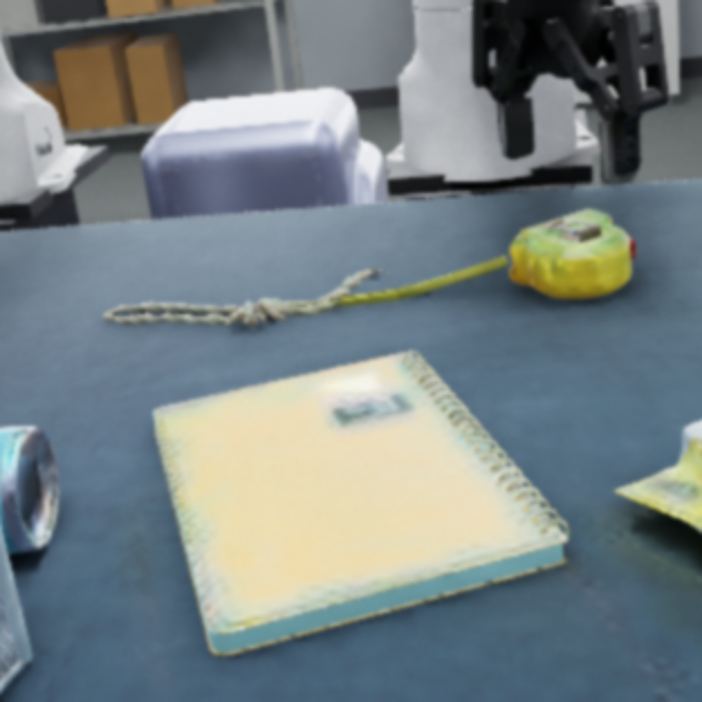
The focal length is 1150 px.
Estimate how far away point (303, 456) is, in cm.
54.7
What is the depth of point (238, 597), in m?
0.447
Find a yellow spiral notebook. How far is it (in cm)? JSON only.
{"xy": [268, 474], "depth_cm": 53.5}
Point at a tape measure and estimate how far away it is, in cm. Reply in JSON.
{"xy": [570, 254], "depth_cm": 69.8}
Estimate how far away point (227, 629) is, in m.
0.430
